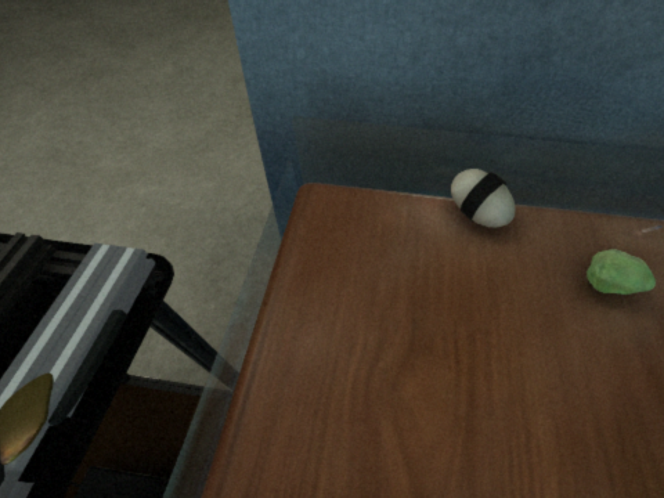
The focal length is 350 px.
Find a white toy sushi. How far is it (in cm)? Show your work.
Position in the image: (487, 204)
Edge pixels: (452, 197), (511, 197)
Span in pixels = 511 - 452 = 59 px
Real span ≈ 4.3 cm
Distance = focal length * real span / span in pixels = 350 * 4.3 / 59 = 25.5 cm
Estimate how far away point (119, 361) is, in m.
0.248
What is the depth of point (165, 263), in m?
0.293
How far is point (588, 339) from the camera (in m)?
0.237
